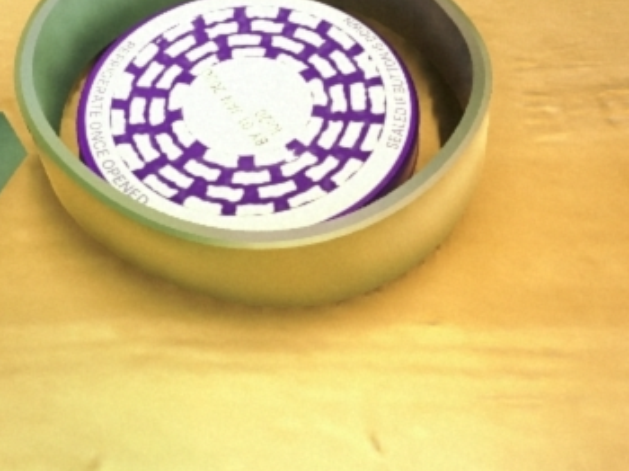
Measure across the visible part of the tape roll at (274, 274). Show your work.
Actual size ≈ 7.6 cm
Edges: (22, 112), (488, 112)
Size in the image = 488 - 22 = 466 px
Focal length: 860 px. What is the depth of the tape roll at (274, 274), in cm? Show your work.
Depth = focal length * actual size / size in the image = 860 * 7.6 / 466 = 14.0 cm
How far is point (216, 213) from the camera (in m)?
0.149
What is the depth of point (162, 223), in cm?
12.8
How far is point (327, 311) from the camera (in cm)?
14.5
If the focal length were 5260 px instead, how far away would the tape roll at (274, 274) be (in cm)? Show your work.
Depth = focal length * actual size / size in the image = 5260 * 7.6 / 466 = 85.8 cm
